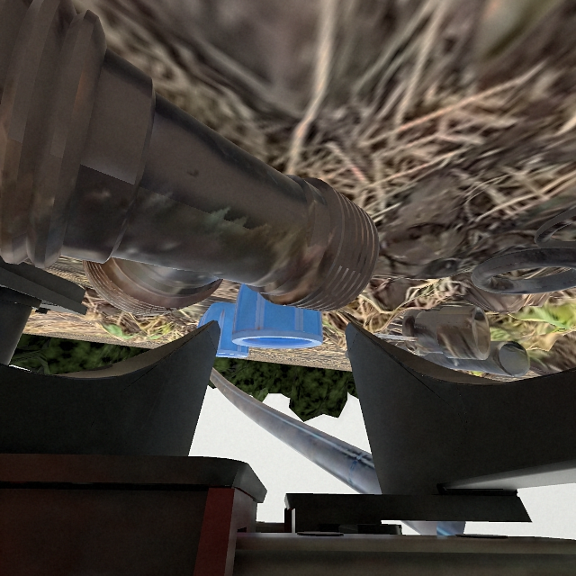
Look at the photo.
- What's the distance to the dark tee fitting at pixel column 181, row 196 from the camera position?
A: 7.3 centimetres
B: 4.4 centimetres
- B
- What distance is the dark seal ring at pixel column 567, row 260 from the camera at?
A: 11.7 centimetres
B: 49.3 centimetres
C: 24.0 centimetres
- A
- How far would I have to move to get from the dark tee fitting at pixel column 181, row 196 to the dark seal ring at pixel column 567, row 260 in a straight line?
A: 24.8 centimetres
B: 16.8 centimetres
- B
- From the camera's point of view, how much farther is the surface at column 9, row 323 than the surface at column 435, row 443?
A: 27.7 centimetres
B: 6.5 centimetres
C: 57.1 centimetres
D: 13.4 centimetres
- D
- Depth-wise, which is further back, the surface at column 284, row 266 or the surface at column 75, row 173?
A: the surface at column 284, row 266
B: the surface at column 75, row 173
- A
